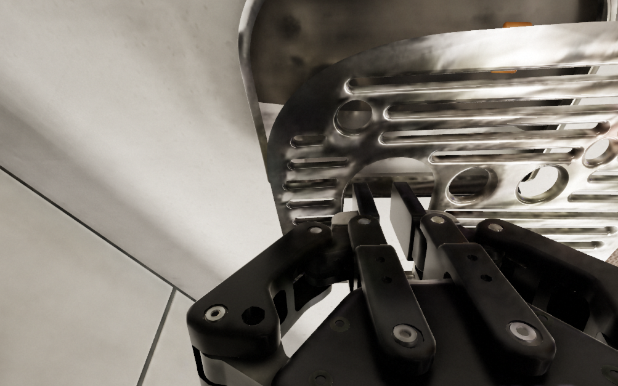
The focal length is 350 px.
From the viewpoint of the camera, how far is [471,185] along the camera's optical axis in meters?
0.224

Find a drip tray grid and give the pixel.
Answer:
[543, 47]

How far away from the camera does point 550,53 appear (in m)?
0.113

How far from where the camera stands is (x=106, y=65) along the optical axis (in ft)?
0.741

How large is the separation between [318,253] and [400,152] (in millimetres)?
52

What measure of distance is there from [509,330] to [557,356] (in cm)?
1.3

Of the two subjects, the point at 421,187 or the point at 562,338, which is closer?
the point at 562,338

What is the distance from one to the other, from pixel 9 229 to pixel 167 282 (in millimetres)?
147

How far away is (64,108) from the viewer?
0.246m

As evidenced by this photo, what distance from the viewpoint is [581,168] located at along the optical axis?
14.3 centimetres

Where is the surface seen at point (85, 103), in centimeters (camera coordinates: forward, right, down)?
(24.3, -15.7, -6.3)

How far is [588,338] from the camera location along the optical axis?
81 millimetres

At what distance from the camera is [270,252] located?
0.363ft

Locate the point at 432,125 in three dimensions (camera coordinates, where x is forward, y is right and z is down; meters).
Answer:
(0.129, 0.046, -0.025)

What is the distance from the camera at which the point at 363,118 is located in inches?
8.41

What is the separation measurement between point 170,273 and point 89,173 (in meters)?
0.134

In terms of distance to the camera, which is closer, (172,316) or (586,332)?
(586,332)

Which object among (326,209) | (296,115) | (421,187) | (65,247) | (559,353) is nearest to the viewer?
(559,353)
